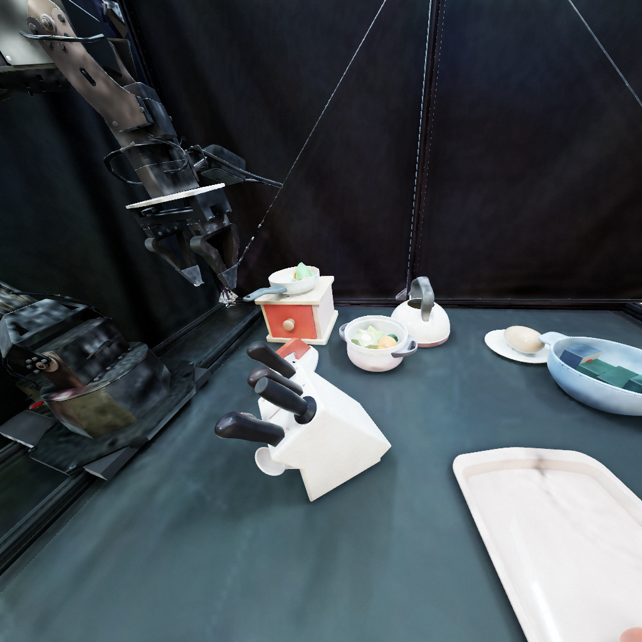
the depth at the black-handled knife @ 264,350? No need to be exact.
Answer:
20 centimeters
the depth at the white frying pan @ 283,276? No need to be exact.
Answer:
53 centimeters
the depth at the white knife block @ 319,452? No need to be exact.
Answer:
20 centimeters
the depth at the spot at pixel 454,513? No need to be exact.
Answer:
21 centimeters
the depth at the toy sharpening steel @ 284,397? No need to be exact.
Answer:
16 centimeters
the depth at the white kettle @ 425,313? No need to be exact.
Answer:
41 centimeters
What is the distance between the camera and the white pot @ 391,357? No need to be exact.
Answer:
37 centimeters
